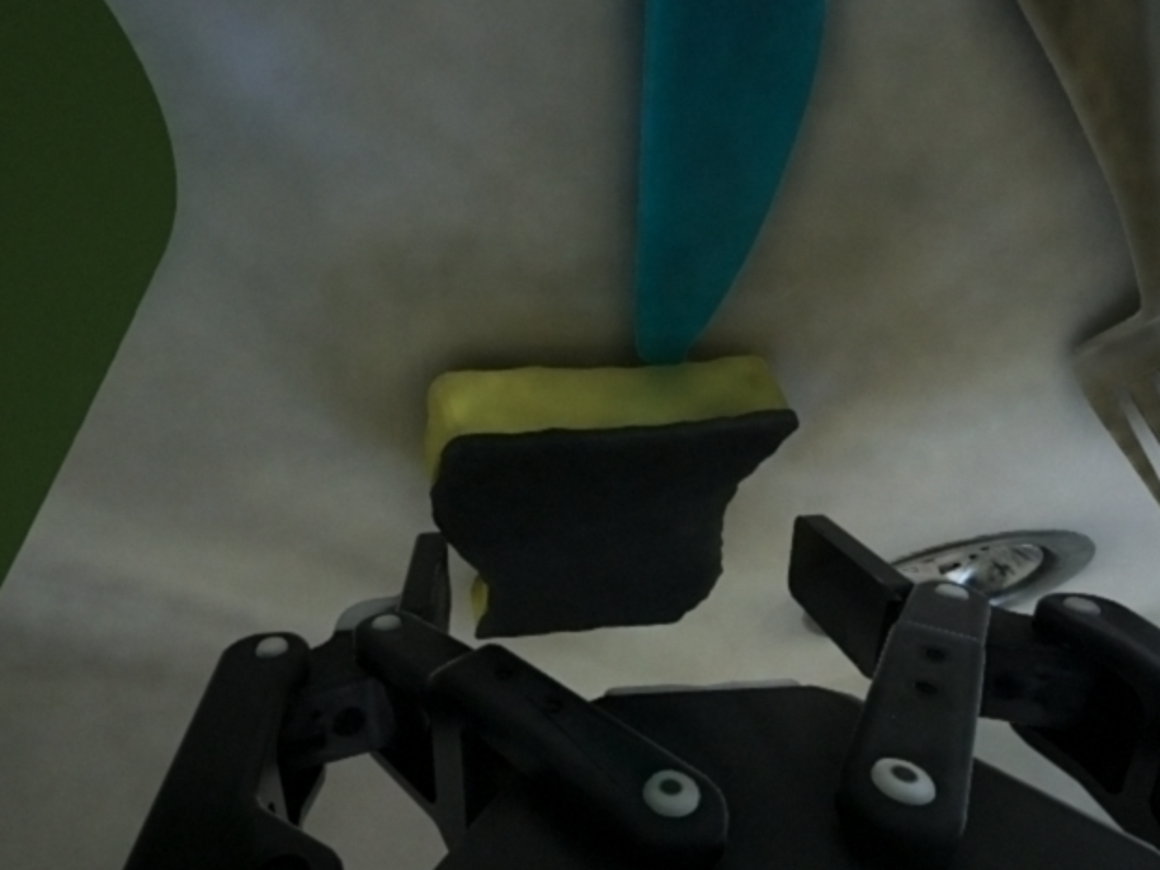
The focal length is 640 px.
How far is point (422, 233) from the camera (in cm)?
10.3
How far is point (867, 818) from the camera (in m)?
0.068
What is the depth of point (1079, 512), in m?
0.223
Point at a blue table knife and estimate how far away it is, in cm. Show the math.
Pixel: (750, 34)
Edges: (645, 54), (817, 59)
Size in the image = sqrt((817 - 645)^2 + (59 - 54)^2) = 172 px
Physical size: about 2.3 cm
Distance from the camera = focal length * physical size / size in the image = 640 * 2.3 / 172 = 8.6 cm
